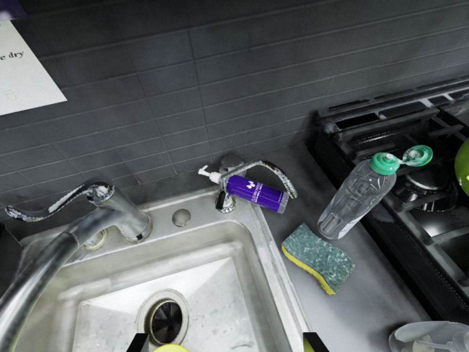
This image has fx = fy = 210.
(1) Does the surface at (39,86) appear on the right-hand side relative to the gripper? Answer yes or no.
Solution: no
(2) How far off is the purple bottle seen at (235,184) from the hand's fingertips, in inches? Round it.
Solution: about 14in
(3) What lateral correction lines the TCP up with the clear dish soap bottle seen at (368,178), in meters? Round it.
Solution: right 0.20m
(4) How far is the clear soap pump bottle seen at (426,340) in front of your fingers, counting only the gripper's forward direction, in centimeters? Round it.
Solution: about 14cm
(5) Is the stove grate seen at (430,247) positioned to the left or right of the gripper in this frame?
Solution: right
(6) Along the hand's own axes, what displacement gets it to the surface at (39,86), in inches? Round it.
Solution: left 11in, then up 9in, then forward 6in
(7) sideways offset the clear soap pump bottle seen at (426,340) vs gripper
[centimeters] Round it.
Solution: right 25cm
